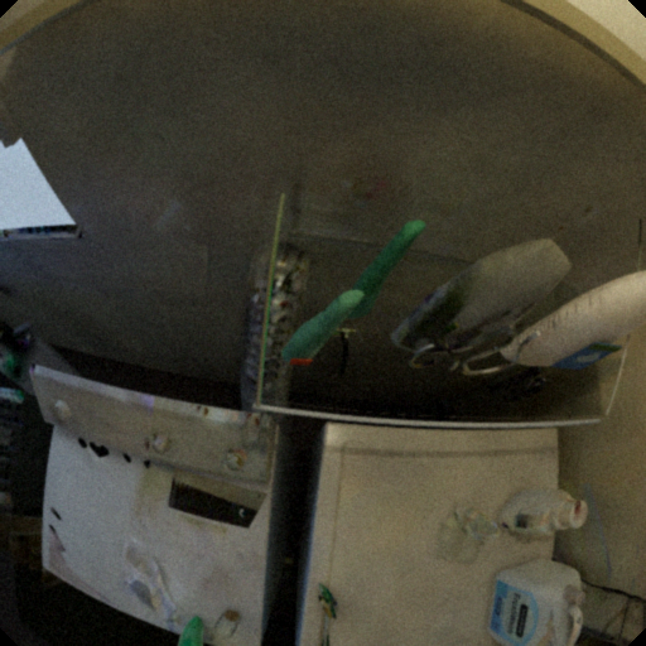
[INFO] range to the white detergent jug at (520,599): 36.8 centimeters
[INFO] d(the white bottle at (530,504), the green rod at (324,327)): 65.7 centimeters
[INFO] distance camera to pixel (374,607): 47.5 centimeters
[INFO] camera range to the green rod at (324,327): 31.7 centimeters
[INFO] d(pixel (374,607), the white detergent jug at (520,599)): 33.5 centimeters
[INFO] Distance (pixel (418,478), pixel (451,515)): 13.2 centimeters
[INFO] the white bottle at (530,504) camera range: 50.4 centimeters
